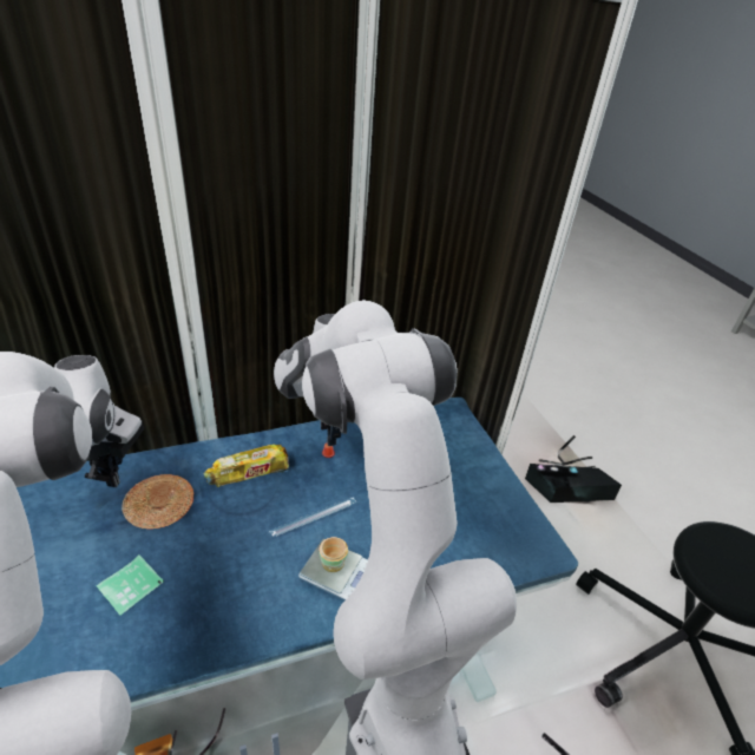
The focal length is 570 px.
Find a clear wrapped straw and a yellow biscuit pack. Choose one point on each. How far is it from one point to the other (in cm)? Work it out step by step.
Clear wrapped straw: pixel (346, 504), depth ~ 132.9 cm
Yellow biscuit pack: pixel (276, 458), depth ~ 137.9 cm
Offset in the image plane ~ 19.8 cm
Depth offset = 137.9 - 132.9 = 5.0 cm
Straight-line distance = sqrt(offset in the image plane**2 + depth offset**2) = sqrt(19.8**2 + 5.0**2) = 20.4 cm
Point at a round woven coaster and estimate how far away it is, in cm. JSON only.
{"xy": [164, 505], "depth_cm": 129.6}
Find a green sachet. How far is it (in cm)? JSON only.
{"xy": [142, 572], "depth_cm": 116.2}
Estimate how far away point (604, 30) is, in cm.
111.5
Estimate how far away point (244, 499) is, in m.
1.331
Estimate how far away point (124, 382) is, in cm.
139.4
